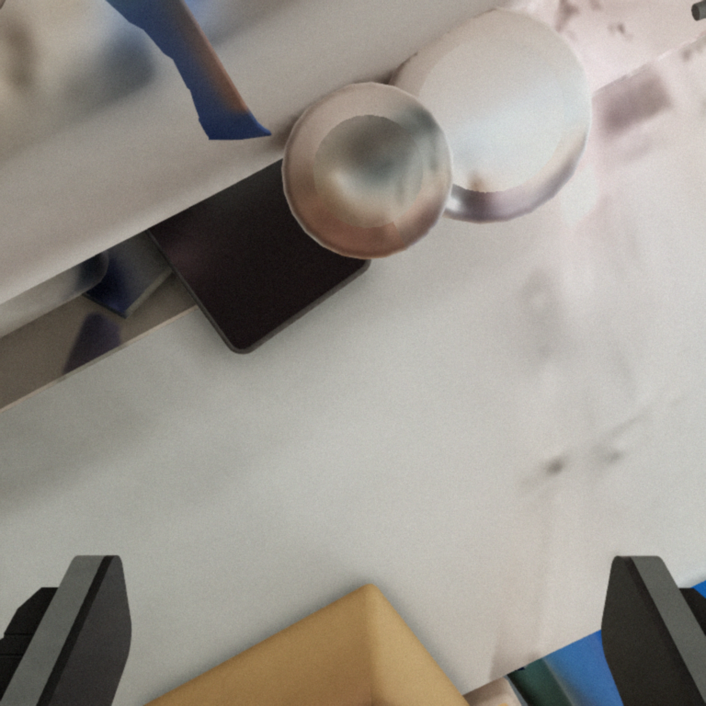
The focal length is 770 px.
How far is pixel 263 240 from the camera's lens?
0.333 m

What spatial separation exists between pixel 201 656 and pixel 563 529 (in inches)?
7.70

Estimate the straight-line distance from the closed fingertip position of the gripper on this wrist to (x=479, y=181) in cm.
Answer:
7.6

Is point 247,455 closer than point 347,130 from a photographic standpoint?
No

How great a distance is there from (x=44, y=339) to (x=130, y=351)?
41 millimetres

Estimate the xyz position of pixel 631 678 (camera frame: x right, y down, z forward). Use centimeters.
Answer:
(4.5, 5.3, 12.4)

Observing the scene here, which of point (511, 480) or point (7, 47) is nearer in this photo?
point (7, 47)

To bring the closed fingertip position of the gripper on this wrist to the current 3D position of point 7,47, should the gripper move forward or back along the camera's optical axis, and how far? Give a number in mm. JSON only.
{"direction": "back", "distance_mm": 25}

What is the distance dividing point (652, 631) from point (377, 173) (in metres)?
0.088

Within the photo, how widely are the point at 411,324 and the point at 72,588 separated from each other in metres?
0.255

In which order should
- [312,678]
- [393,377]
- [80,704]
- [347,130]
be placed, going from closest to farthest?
1. [80,704]
2. [347,130]
3. [312,678]
4. [393,377]

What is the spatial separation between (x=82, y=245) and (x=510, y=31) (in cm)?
9.2

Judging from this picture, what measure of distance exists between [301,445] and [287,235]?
0.341 ft

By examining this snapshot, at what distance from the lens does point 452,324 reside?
1.184ft

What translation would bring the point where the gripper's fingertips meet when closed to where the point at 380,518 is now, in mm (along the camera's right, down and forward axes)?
(11, 41, 239)

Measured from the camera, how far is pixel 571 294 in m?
0.358

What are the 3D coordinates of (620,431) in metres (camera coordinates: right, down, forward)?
(0.130, 0.038, 0.371)

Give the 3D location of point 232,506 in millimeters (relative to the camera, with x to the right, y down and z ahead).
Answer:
(-60, 76, 379)

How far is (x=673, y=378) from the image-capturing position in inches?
14.40

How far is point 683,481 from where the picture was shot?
14.80 inches

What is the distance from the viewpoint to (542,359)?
364 mm

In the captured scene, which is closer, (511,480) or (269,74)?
(269,74)

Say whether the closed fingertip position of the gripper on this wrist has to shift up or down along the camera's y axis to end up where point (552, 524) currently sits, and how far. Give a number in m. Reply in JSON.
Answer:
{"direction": "down", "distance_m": 0.045}

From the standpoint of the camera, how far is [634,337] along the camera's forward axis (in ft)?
1.187

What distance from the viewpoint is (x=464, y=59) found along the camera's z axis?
0.140m

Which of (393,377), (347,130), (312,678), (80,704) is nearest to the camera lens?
(80,704)

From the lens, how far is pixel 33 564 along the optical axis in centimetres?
38.6
